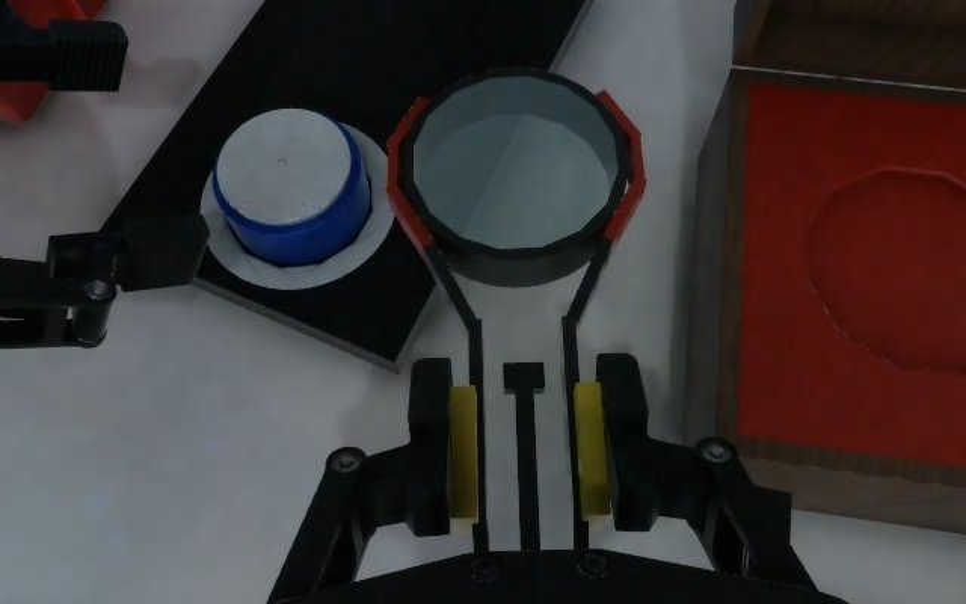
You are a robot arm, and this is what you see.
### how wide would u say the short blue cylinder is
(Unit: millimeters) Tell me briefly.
About 43 mm, judging by the image.

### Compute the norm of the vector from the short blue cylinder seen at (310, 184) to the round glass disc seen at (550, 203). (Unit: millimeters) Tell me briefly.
Straight line: 81 mm.

